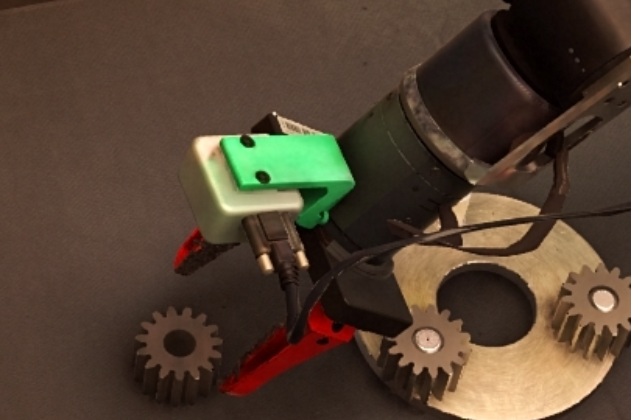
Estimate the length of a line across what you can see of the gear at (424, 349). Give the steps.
True span ≈ 4.4 cm
Opposite edges: (406, 401), (437, 316)
Apparent span = sqrt((437 - 406)^2 + (401 - 316)^2) = 90 px
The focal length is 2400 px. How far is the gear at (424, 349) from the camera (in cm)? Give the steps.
Depth = focal length * true span / apparent span = 2400 * 4.4 / 90 = 117.3 cm
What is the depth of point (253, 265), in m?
1.21
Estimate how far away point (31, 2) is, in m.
2.03
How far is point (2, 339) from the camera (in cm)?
116.5
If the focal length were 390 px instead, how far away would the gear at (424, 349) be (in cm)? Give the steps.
Depth = focal length * true span / apparent span = 390 * 4.4 / 90 = 19.1 cm
